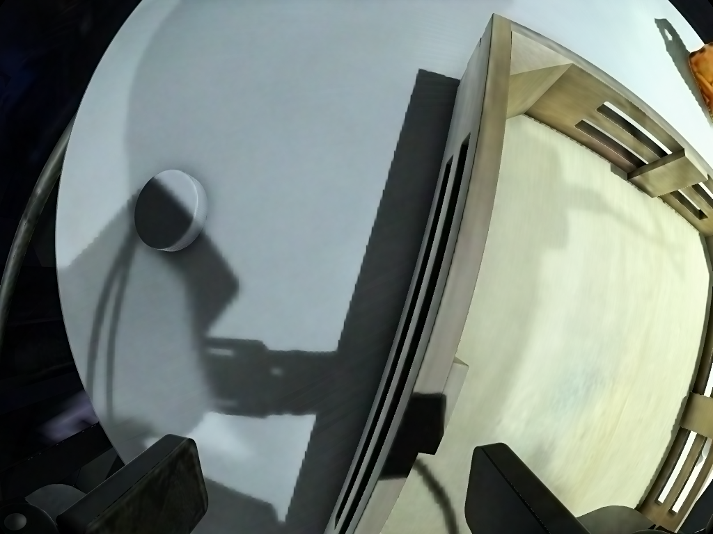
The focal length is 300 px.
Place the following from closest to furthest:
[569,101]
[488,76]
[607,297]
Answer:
[488,76] < [569,101] < [607,297]

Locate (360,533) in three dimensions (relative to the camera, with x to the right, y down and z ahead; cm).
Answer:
(0.1, 9.1, 7.5)

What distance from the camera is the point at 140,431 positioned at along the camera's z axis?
12.9 cm

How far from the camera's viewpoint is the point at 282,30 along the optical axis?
14.2 centimetres

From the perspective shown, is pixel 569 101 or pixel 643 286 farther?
pixel 643 286

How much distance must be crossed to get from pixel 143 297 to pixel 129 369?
0.044 metres

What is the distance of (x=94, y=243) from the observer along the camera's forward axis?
135 mm

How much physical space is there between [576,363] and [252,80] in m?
0.235

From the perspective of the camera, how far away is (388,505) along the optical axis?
7.6 centimetres

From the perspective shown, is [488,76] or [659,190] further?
[659,190]

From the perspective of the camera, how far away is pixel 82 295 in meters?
0.134

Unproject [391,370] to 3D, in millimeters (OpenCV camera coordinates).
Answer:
(14, 42, 118)

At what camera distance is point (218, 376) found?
0.432 feet

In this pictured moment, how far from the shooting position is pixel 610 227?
0.132 metres

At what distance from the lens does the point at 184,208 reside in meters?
0.125

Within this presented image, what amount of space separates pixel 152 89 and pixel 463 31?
0.657 feet

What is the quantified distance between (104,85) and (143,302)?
0.173 m

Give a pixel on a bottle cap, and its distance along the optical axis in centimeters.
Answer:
[166, 195], 12.5 centimeters
